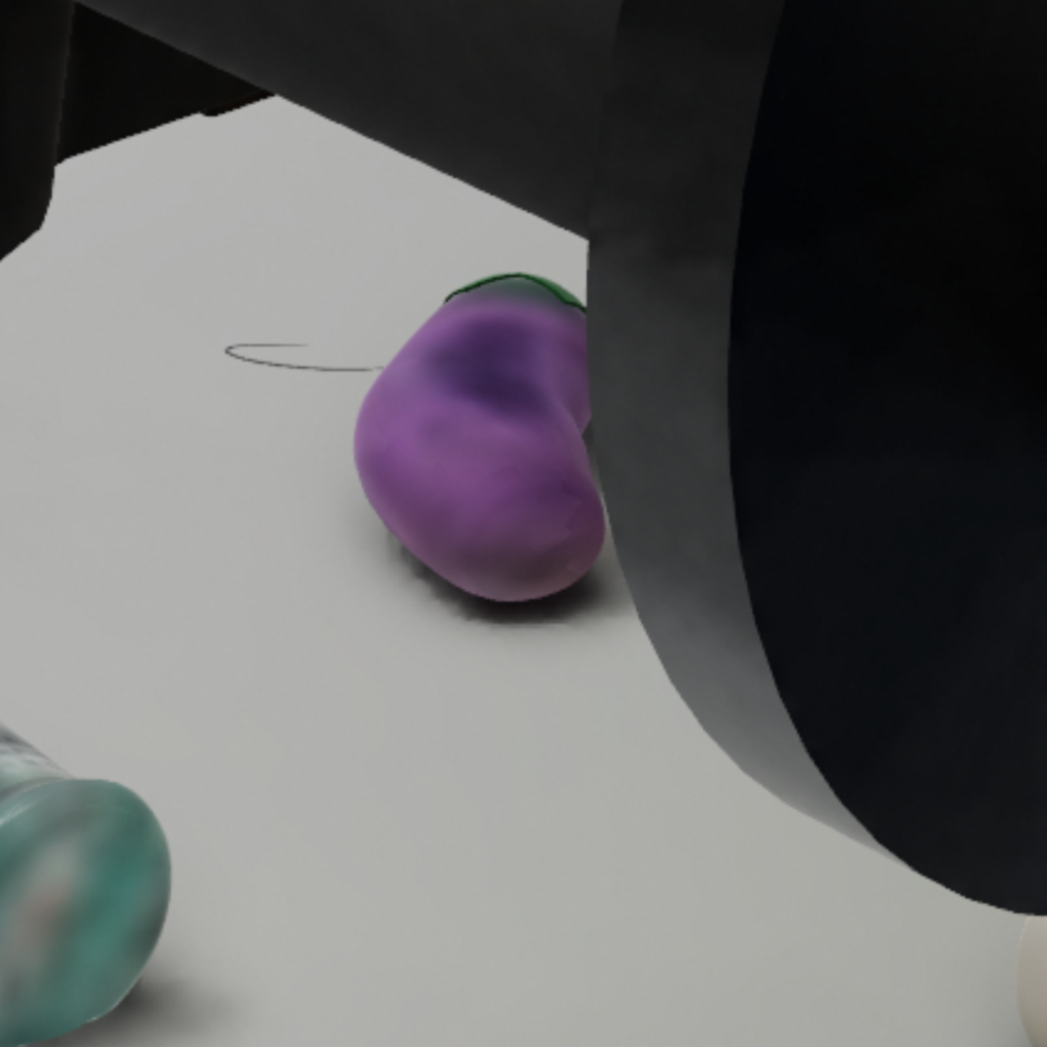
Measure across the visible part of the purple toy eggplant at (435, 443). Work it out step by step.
Physical span ≈ 4.2 cm
Opposite edges: (354, 451), (583, 430)
Span in the image = √((583 - 354)² + (451 - 430)²) = 230 px
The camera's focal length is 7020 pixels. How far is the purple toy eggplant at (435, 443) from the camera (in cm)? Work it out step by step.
Distance = focal length · physical span / span in the image = 7020 · 4.2 / 230 = 128.2 cm
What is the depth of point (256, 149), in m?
1.390
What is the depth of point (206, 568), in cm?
124.0
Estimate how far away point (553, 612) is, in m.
1.227
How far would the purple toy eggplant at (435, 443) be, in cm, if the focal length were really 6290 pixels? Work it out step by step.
Distance = focal length · physical span / span in the image = 6290 · 4.2 / 230 = 114.9 cm
